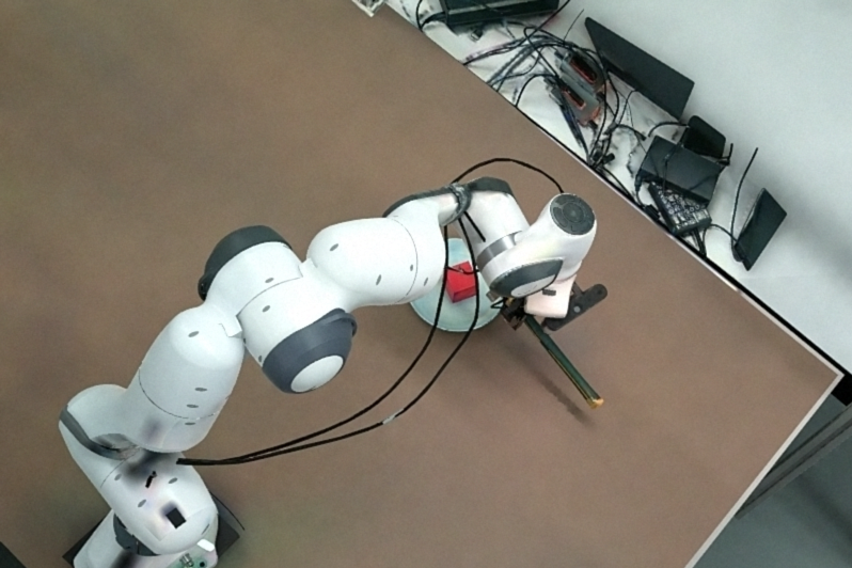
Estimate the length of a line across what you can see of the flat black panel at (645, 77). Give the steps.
Real size ~ 22.9 cm
Opposite edges: (592, 44), (686, 103)
Size in the image = sqrt((686 - 592)**2 + (103 - 44)**2) = 111 px
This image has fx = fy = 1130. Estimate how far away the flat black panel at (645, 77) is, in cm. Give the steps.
Distance = focal length * real size / size in the image = 1130 * 22.9 / 111 = 233.1 cm
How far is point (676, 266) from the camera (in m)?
2.142
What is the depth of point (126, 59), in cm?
214.8
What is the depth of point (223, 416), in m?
1.903
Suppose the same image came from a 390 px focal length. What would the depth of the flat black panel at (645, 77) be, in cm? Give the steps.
Distance = focal length * real size / size in the image = 390 * 22.9 / 111 = 80.5 cm
